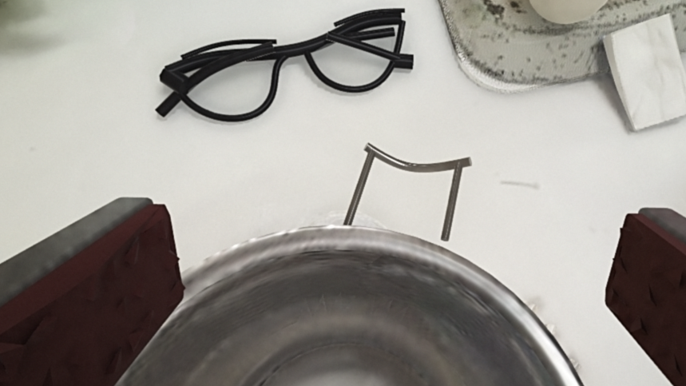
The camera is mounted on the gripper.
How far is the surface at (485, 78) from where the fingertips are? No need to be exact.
21 cm.

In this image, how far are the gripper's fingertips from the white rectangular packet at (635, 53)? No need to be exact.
25 cm.

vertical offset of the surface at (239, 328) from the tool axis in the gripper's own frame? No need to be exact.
5 cm down.

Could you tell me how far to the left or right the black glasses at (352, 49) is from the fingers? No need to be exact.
2 cm to the left.

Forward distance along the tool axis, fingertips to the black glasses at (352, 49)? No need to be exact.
21 cm.

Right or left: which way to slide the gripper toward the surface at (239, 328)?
Left.

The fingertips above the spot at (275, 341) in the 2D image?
Yes.

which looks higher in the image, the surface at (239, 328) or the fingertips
The fingertips.

